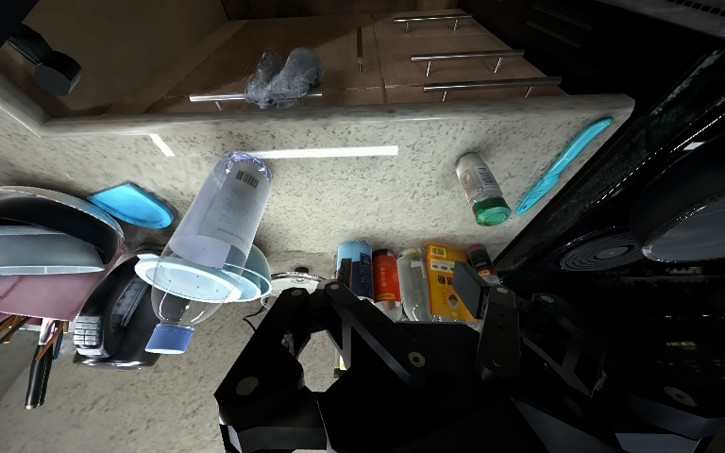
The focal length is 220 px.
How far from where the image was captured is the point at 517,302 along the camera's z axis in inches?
4.54

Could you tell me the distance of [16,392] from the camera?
629mm

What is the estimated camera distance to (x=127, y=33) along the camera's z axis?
0.43m

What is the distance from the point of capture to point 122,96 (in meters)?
0.42

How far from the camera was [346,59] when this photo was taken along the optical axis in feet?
1.64

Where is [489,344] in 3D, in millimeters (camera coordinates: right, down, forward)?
(43, 40, 75)

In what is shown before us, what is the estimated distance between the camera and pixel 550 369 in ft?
1.65

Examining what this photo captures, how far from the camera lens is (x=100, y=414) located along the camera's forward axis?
589 millimetres

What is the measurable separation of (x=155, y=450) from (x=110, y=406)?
0.639ft

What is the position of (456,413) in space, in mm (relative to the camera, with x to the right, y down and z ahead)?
(25, 51, 59)

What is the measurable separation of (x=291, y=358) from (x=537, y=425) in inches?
2.58

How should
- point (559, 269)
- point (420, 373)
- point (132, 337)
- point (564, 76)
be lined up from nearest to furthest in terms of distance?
point (420, 373) → point (564, 76) → point (132, 337) → point (559, 269)

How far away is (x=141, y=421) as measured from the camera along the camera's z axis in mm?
577

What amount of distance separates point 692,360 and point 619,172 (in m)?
0.60

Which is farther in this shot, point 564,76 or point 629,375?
point 564,76

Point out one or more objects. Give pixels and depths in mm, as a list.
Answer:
- clear plastic bottle (207, 231): 234 mm
- drawer (386, 30): 631 mm
- frying pan (663, 193): 278 mm

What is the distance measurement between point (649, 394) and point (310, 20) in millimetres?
1022

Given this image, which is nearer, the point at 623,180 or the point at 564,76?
the point at 623,180
